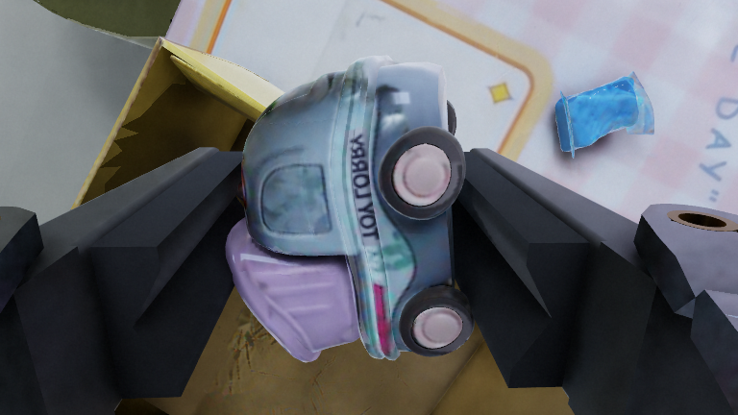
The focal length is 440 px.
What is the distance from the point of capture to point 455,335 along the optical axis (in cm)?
7.9

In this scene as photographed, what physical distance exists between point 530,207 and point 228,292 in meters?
0.055

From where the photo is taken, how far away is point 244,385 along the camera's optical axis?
0.303 metres

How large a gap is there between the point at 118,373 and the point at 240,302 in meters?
0.247

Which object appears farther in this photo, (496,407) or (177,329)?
(496,407)

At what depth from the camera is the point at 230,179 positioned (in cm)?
8.2

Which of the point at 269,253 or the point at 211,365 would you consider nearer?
the point at 269,253

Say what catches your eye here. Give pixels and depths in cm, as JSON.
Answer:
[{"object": "toy truck", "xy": [317, 203], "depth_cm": 7.6}]

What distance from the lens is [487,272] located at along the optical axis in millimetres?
76

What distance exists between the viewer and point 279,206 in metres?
0.078

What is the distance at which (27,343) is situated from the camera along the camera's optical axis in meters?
0.040

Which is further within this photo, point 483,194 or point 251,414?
point 251,414

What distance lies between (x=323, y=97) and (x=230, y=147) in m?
0.213

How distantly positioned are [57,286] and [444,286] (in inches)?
2.28

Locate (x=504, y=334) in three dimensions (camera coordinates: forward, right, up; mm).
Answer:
(63, 20, -18)

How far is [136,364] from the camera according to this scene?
0.181ft

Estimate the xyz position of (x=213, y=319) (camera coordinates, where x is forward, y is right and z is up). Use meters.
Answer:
(0.072, -0.025, -0.018)

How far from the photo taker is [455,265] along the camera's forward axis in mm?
88
